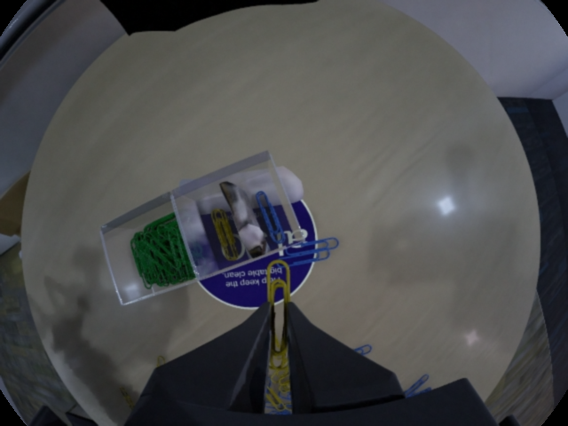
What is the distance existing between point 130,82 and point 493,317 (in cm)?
60.0

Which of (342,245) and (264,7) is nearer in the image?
(342,245)

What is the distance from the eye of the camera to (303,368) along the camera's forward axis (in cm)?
4.3

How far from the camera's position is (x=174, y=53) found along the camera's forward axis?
0.24 meters

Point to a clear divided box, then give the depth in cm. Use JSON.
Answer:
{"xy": [210, 193], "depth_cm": 21.1}

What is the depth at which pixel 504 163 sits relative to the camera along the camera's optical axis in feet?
0.73

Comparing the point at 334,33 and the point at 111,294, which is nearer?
the point at 111,294

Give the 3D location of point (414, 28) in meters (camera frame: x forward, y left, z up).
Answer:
(0.252, -0.216, 0.306)

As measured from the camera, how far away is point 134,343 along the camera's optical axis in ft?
0.65

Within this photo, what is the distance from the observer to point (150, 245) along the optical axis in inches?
7.49

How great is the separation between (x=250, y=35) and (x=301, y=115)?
15.1 centimetres

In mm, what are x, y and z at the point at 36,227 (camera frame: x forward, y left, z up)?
(213, 394, -23)

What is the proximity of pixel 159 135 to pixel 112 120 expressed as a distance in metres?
0.10

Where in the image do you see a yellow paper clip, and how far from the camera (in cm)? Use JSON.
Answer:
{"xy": [286, 292], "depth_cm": 10.6}

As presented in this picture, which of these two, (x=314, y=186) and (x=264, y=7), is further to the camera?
(x=264, y=7)

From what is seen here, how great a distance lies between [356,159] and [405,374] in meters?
0.25

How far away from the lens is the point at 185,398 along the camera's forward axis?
3.0 centimetres

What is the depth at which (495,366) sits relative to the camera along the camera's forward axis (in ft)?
0.61

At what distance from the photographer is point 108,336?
0.647 ft
